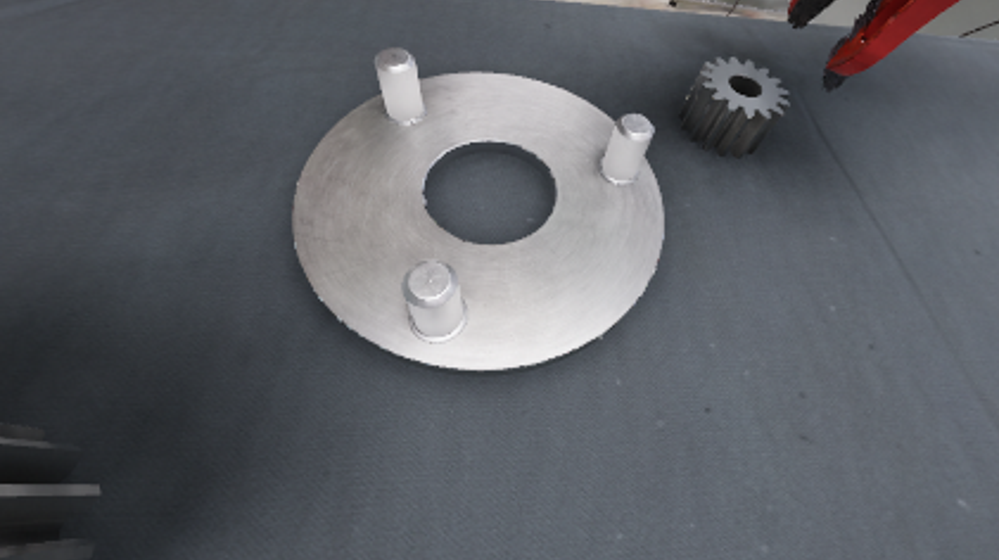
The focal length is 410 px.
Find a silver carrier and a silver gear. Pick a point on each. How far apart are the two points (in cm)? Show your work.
Silver carrier: pixel (601, 164), depth ≈ 17.2 cm
Silver gear: pixel (734, 96), depth ≈ 18.2 cm
Difference across the image ≈ 6.8 cm
Depth difference = 18.2 − 17.2 = 1.0 cm
Straight-line distance = √(difference across the image² + depth difference²) = √(6.8² + 1.0²) = 6.9 cm
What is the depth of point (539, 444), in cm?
12.2
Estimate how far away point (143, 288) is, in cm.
13.0
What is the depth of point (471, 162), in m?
0.17
